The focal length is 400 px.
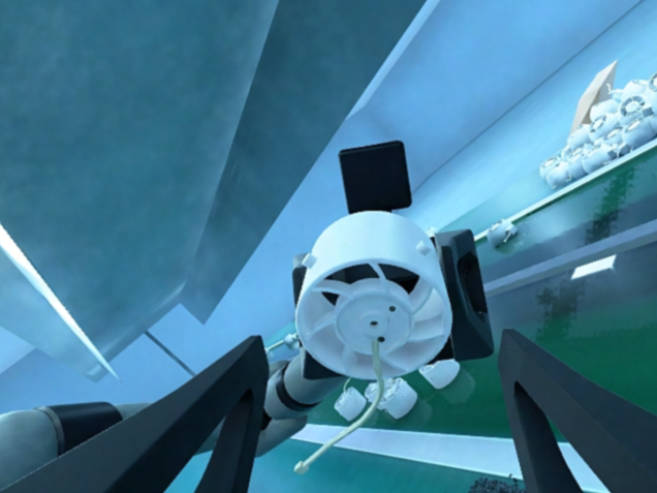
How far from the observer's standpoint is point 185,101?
3.870 ft

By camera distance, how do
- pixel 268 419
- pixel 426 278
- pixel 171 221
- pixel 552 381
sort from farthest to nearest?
pixel 171 221, pixel 268 419, pixel 426 278, pixel 552 381

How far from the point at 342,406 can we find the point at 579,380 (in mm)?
686

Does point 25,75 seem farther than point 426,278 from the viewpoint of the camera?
Yes

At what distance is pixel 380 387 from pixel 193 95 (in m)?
1.193

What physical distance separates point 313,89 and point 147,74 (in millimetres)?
437

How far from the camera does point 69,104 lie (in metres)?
0.875

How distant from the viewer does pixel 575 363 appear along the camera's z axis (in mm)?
373

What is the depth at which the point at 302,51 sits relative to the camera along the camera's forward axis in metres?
1.161

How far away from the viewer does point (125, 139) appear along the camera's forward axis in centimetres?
111.2

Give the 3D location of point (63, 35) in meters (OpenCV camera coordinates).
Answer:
(-0.409, -0.329, 0.740)

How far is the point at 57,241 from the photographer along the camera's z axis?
1.280 m

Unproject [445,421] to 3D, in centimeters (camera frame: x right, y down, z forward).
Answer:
(15.2, 22.2, 47.5)

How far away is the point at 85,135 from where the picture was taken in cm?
98.6

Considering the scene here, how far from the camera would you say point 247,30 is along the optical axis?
1.121 metres

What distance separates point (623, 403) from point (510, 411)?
0.040 metres
